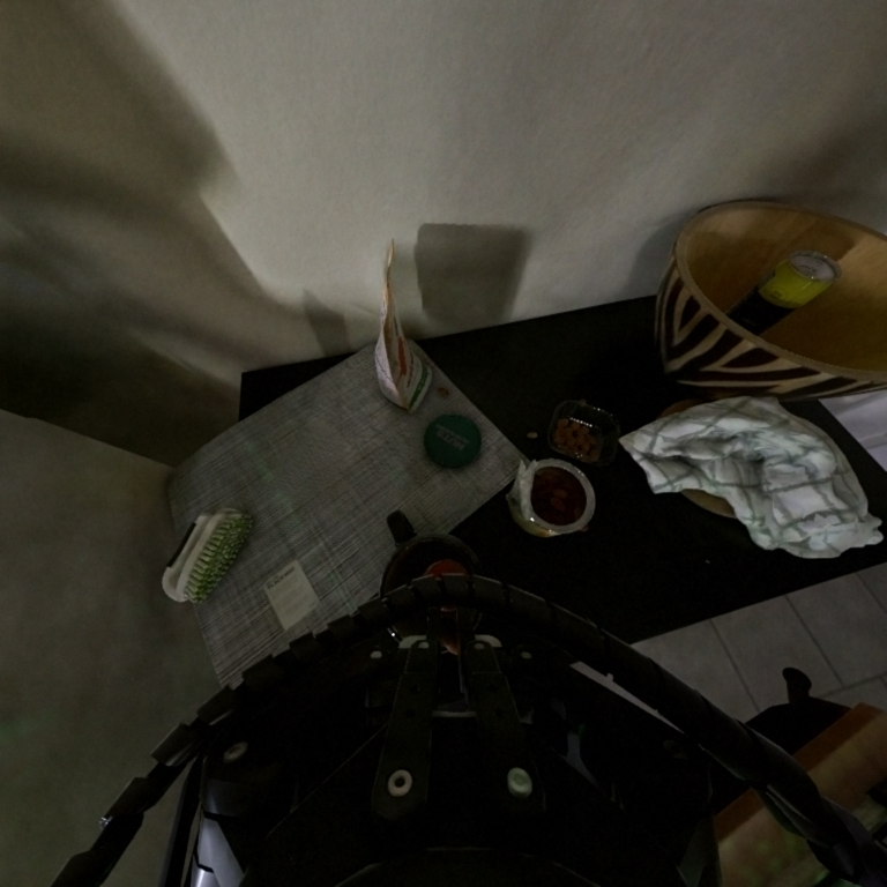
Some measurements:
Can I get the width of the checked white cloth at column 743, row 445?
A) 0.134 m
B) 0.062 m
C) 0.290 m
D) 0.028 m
A) 0.134 m
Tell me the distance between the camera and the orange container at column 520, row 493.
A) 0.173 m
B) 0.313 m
B) 0.313 m
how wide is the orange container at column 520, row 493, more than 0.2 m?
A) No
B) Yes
A) No
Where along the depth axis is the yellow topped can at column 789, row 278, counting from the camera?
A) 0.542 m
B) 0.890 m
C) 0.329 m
C) 0.329 m
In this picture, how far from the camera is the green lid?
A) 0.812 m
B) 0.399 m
B) 0.399 m
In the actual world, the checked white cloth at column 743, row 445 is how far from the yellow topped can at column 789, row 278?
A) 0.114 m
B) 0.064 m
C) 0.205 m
C) 0.205 m
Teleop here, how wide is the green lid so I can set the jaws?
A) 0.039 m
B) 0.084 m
B) 0.084 m
